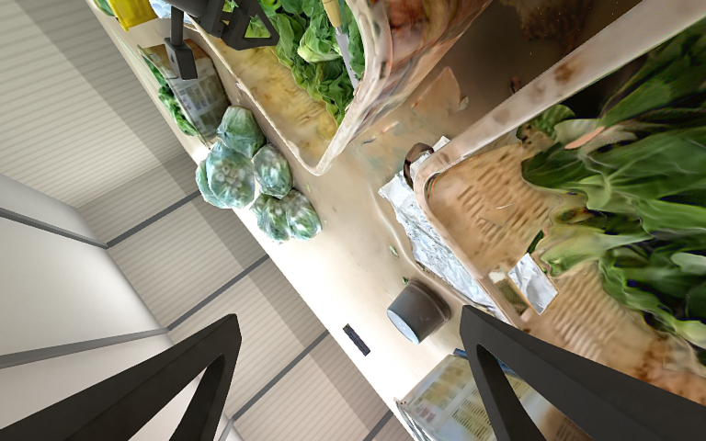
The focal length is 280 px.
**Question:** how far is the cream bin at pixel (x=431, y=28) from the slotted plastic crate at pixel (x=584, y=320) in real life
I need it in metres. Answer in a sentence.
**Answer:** The 3D distance between the slotted plastic crate at pixel (x=584, y=320) and the cream bin at pixel (x=431, y=28) comes to 0.480 metres.

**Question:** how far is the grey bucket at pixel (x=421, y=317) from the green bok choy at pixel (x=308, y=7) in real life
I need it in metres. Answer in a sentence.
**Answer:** The 3D distance between the green bok choy at pixel (x=308, y=7) and the grey bucket at pixel (x=421, y=317) comes to 1.287 metres.

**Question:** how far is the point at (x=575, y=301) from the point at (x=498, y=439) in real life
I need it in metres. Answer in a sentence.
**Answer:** The 3D distance between the point at (x=498, y=439) and the point at (x=575, y=301) comes to 0.448 metres.

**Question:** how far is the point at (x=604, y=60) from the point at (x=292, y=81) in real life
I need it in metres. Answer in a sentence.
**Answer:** The 3D distance between the point at (x=292, y=81) and the point at (x=604, y=60) comes to 0.702 metres.

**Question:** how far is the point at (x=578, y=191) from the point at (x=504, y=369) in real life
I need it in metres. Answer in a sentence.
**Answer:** The 3D distance between the point at (x=504, y=369) and the point at (x=578, y=191) comes to 0.857 metres.

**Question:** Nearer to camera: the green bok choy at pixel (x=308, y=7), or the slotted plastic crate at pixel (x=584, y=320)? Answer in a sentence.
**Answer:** Of the slotted plastic crate at pixel (x=584, y=320) and the green bok choy at pixel (x=308, y=7), the one nearer the lens is the slotted plastic crate.

